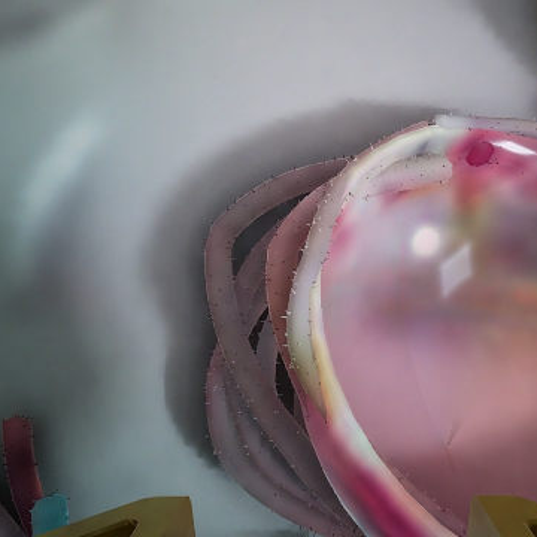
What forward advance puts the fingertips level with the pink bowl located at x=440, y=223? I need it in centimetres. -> roughly 9.6 cm
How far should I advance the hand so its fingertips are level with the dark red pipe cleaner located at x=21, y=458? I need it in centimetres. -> roughly 5.1 cm
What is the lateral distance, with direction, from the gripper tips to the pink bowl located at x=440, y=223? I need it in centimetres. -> 2.8 cm to the right
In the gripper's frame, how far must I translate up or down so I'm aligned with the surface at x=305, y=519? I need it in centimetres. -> 4.8 cm down
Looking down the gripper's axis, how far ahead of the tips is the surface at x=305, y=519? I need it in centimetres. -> roughly 4.7 cm
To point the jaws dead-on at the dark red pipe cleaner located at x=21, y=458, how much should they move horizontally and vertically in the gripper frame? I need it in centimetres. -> 6.3 cm to the left and 3.5 cm down
